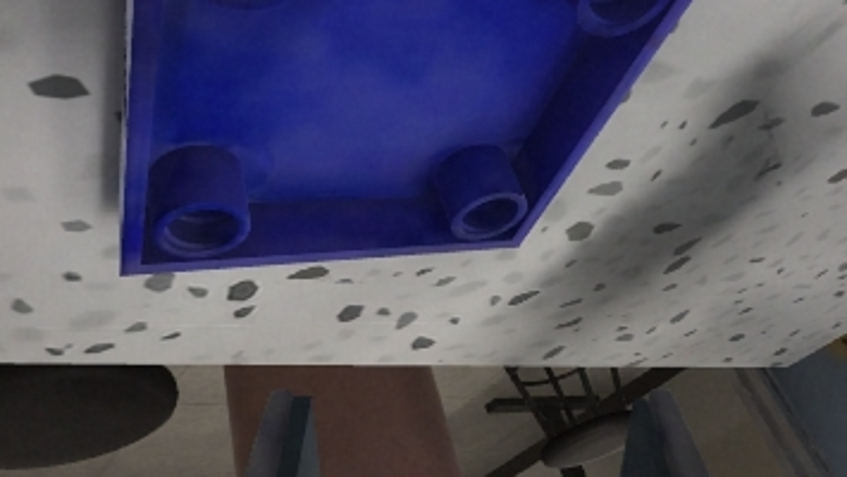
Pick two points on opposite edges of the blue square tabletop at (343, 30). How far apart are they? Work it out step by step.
Physical size ≈ 16.2 cm
Edges: (126, 22), (660, 43)
Size in the image = √((660 − 126)² + (43 − 22)²) = 534 px
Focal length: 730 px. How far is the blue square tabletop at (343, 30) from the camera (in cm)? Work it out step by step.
Depth = focal length × physical size / size in the image = 730 × 16.2 / 534 = 22.1 cm
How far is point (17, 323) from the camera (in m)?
0.314
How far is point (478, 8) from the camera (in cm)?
24.1
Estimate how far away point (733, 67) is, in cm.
32.1
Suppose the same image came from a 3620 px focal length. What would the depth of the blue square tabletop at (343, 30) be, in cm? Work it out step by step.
Depth = focal length × physical size / size in the image = 3620 × 16.2 / 534 = 109.8 cm
